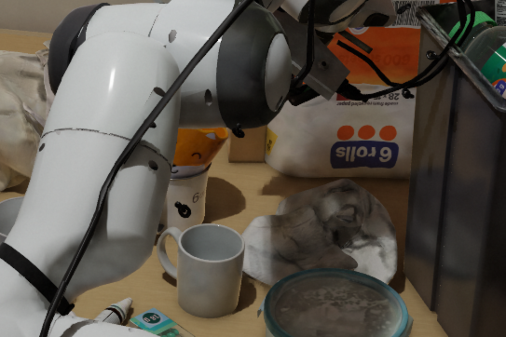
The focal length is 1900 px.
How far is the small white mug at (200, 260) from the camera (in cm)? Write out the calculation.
Real size ≈ 10.8 cm
Endpoints: (200, 224), (200, 317)
Size in pixels = 317 - 224 = 93 px
Depth = focal length * real size / size in pixels = 1900 * 10.8 / 93 = 220.6 cm
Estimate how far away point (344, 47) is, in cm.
213.2
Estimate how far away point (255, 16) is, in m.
1.618
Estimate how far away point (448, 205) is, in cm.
212.1
